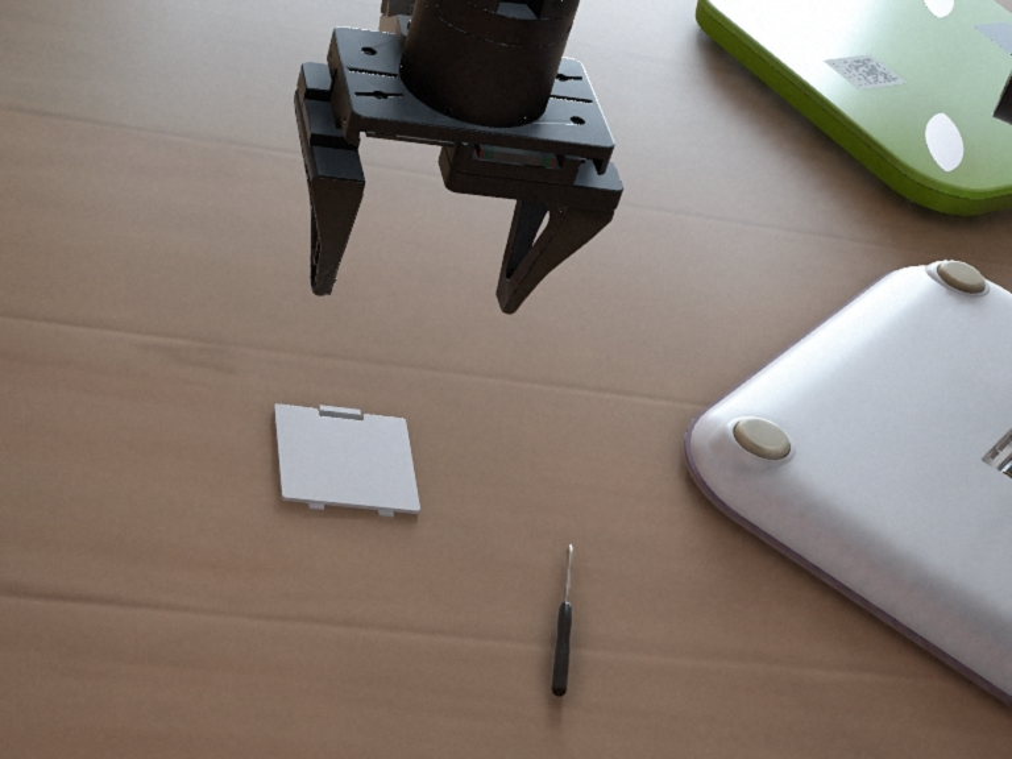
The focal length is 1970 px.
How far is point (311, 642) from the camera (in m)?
0.75
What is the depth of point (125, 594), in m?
0.74
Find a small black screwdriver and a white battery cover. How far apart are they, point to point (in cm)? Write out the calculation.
Small black screwdriver: pixel (560, 677), depth ≈ 76.2 cm
White battery cover: pixel (374, 480), depth ≈ 83.1 cm
Difference in the image plane ≈ 10.6 cm
Depth difference = 83.1 - 76.2 = 6.9 cm
Distance = √(difference in the image plane² + depth difference²) = √(10.6² + 6.9²) = 12.6 cm
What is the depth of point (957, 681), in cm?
83.3
